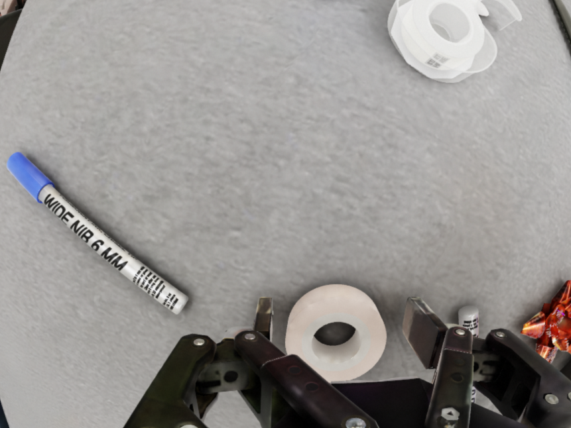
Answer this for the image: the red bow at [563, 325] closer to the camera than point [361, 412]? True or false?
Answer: false
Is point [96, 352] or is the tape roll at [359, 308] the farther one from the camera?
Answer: It would be point [96, 352].
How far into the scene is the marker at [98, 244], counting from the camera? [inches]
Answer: Roughly 6.3 inches.
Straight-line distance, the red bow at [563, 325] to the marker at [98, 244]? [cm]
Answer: They're about 31.2 centimetres apart.
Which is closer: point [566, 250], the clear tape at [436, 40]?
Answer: The closer one is the clear tape at [436, 40].
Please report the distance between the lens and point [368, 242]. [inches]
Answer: Roughly 6.4 inches from the viewpoint.
